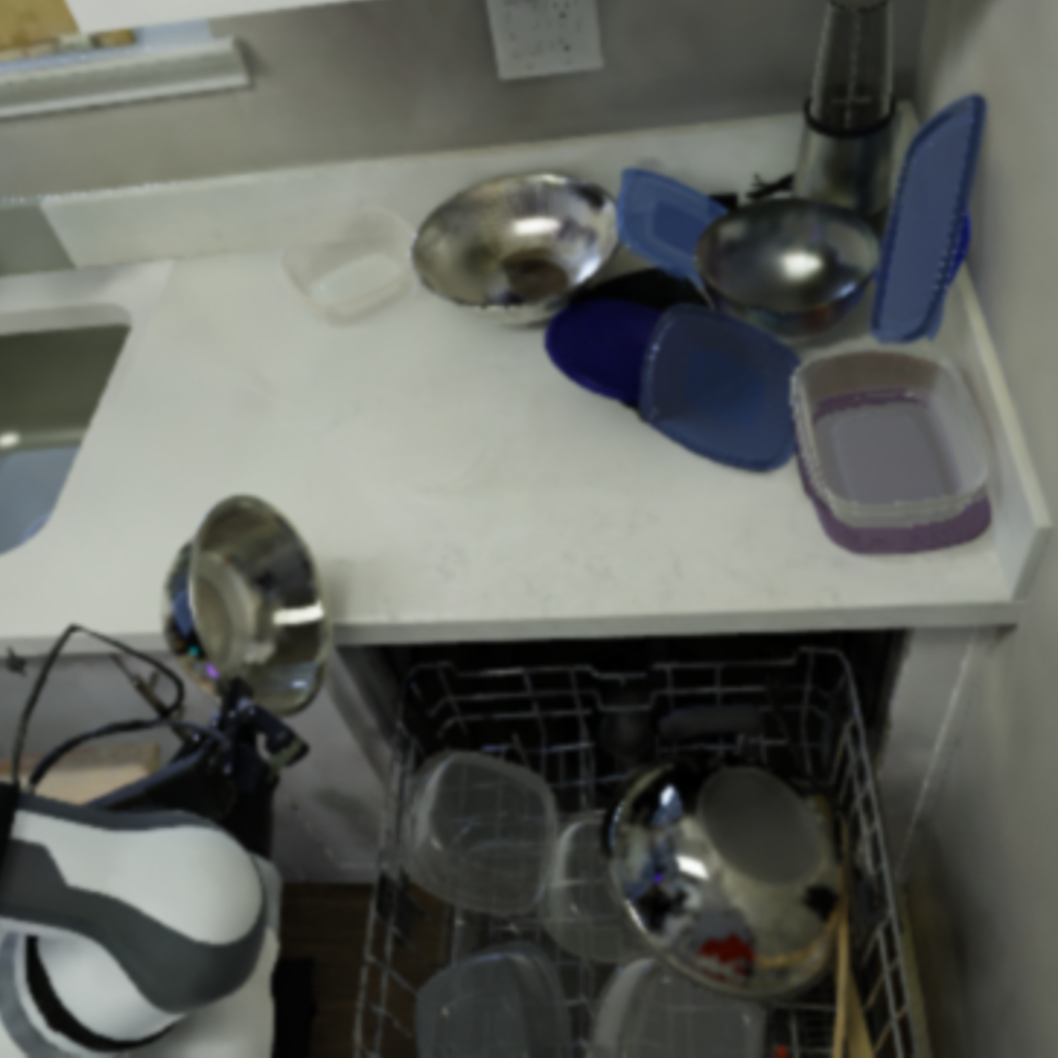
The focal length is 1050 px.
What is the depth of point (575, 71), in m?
1.274
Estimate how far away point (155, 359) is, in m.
1.369
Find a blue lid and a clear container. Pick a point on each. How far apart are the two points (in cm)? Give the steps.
Blue lid: at (724, 421), depth ≈ 107.8 cm
Clear container: at (459, 852), depth ≈ 110.2 cm
Offset in the image plane ≈ 52.6 cm
Depth offset = 110.2 - 107.8 = 2.4 cm
Total distance = sqrt(offset in the image plane^2 + depth offset^2) = sqrt(52.6^2 + 2.4^2) = 52.7 cm
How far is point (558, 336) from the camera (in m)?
1.168
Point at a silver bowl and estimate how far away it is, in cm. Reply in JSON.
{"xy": [255, 598], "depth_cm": 101.4}
